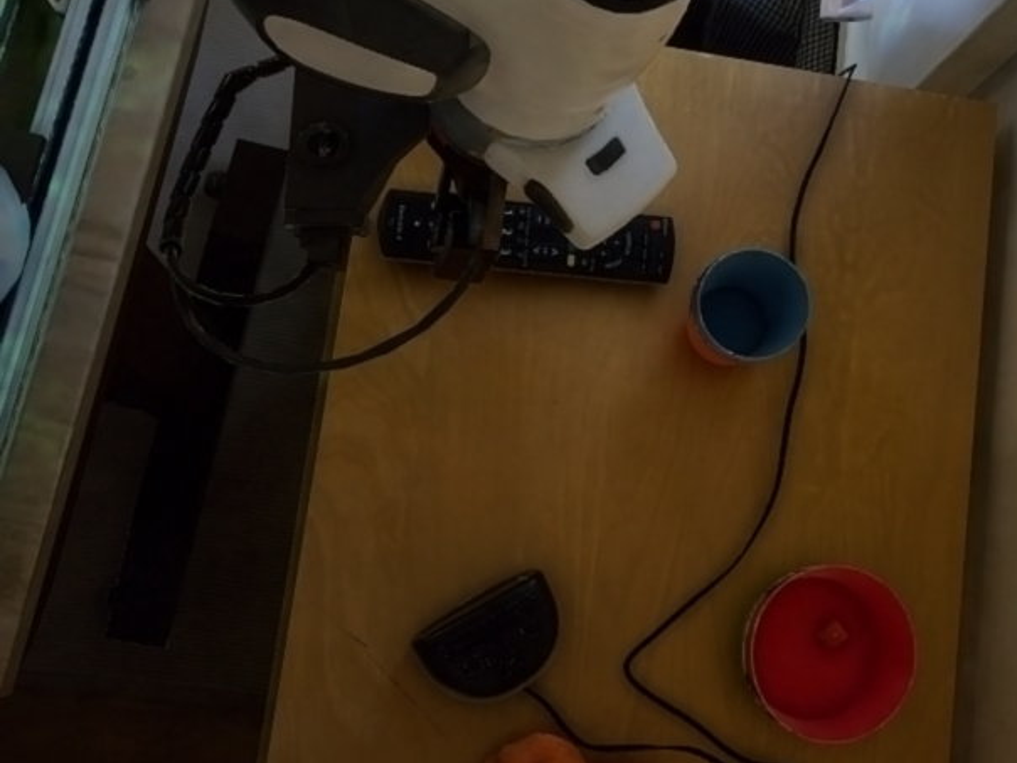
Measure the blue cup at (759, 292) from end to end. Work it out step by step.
Real size ≈ 7.8 cm
Edge pixels: (727, 356), (779, 254)
Apparent size = √((779 − 727)² + (356 − 254)²) = 114 px
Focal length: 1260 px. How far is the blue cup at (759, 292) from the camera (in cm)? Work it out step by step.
Depth = focal length × real size ÷ apparent size = 1260 × 7.8 ÷ 114 = 86.2 cm
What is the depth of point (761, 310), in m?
0.93
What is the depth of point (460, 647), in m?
0.84
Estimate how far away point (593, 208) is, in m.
0.60
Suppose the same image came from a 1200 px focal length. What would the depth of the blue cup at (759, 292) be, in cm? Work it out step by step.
Depth = focal length × real size ÷ apparent size = 1200 × 7.8 ÷ 114 = 82.1 cm
